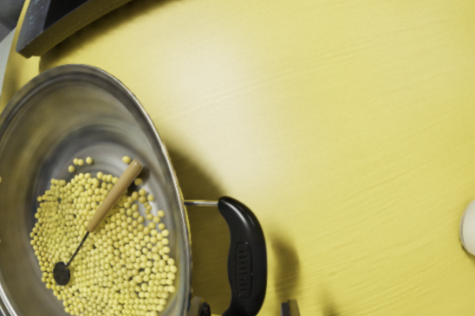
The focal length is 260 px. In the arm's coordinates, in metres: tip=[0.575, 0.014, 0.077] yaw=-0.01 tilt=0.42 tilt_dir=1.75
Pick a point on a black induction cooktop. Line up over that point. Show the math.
Black induction cooktop: pixel (68, 0)
Spot straight below the gripper: (251, 297)
Offset right in the image ≈ -0.256 m
Offset up in the image ≈ 0.286 m
Image right, in the arm's axes = (cos(yaw), sin(yaw)) = (cos(-0.01), sin(-0.01)) = (1.000, -0.010)
Image up, in the arm's axes = (-sin(yaw), cos(yaw)) = (0.010, 1.000)
Move = offset right × image right + offset up × image up = -0.256 × (1.000, -0.010) + 0.286 × (0.010, 1.000) = (-0.253, 0.289) m
New position = tip + move = (0.575, 0.014) + (-0.253, 0.289) = (0.322, 0.303) m
Length of the move = √((-0.253)² + 0.289²) = 0.384 m
Lined up to begin with (within 0.02 m)? 0.384 ≥ 0.02, so no
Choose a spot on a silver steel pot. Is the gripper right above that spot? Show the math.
Silver steel pot: pixel (91, 113)
Spot straight below the gripper: (251, 297)
Offset right in the image ≈ -0.175 m
Offset up in the image ≈ 0.131 m
Image right, in the arm's axes = (cos(yaw), sin(yaw)) = (cos(-0.01), sin(-0.01)) = (1.000, -0.010)
Image up, in the arm's axes = (-sin(yaw), cos(yaw)) = (0.010, 1.000)
Move = offset right × image right + offset up × image up = -0.175 × (1.000, -0.010) + 0.131 × (0.010, 1.000) = (-0.174, 0.133) m
New position = tip + move = (0.575, 0.014) + (-0.174, 0.133) = (0.401, 0.147) m
Length of the move = √((-0.174)² + 0.133²) = 0.219 m
Lined up (within 0.02 m)? 0.219 ≥ 0.02, so no
